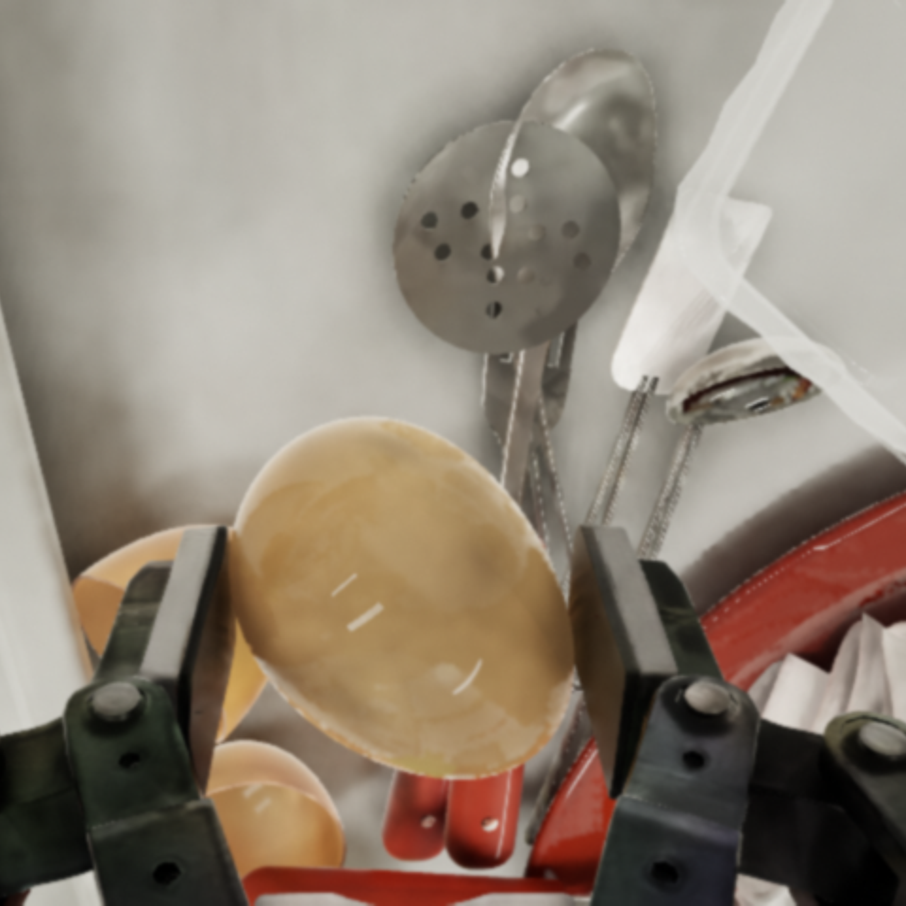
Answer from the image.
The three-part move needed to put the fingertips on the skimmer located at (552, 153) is three centimetres to the right, five centimetres up and seven centimetres forward.
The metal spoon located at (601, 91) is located ten centimetres from the end effector's fingertips.
